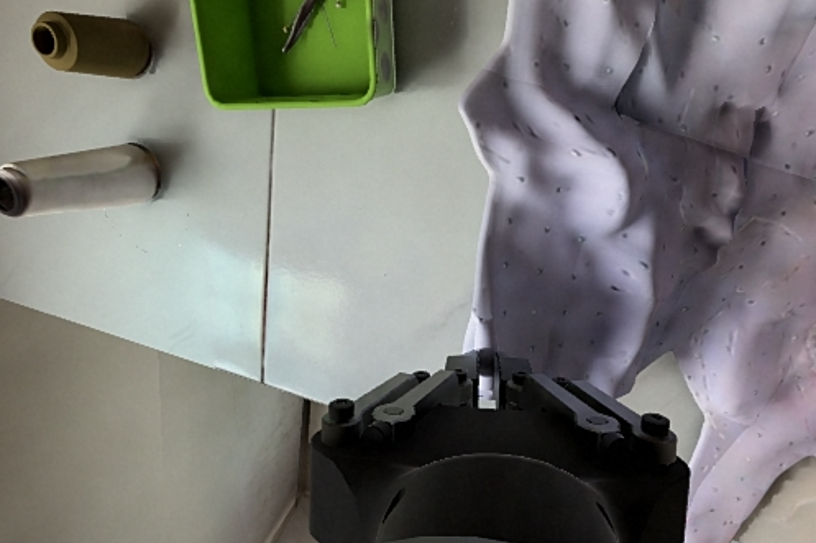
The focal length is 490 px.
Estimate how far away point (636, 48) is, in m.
0.240
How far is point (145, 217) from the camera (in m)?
0.437
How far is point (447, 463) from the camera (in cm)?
9.4
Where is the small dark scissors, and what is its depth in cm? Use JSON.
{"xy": [294, 33], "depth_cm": 34.3}
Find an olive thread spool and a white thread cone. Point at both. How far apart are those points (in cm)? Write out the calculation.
Olive thread spool: pixel (84, 48), depth ≈ 33.5 cm
White thread cone: pixel (97, 173), depth ≈ 36.7 cm
Offset in the image plane ≈ 8.2 cm
Depth offset = 36.7 - 33.5 = 3.2 cm
Distance = sqrt(offset in the image plane^2 + depth offset^2) = sqrt(8.2^2 + 3.2^2) = 8.8 cm
